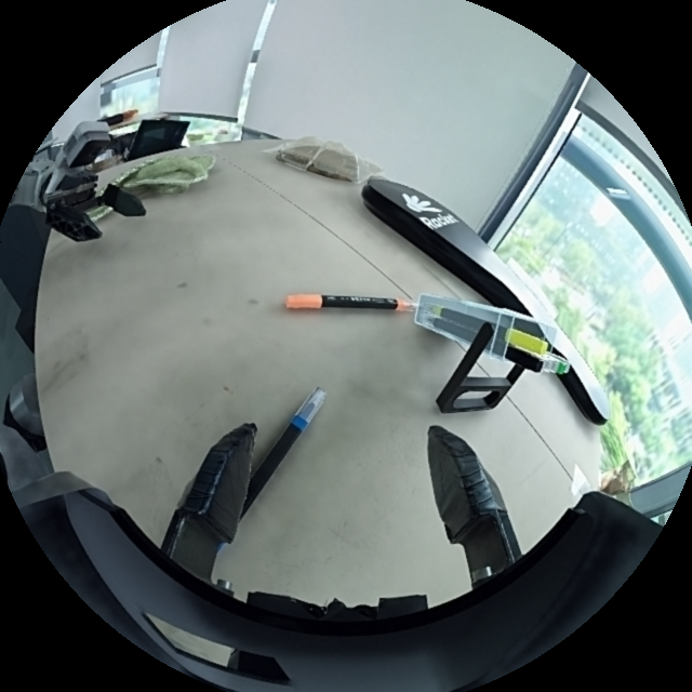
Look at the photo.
What is the depth gap between the gripper fingertips and the surface at <580, 398>, along the approach direction only in centimetres? Number only.
Answer: 13.7
In the wrist camera's image, what's the vertical gap between the orange-capped pen at <359, 303> and the gripper's pointing direction in centimetres?
Answer: up by 0.8
The black racket bag at <449, 230>: left or right of the hand?
Answer: right
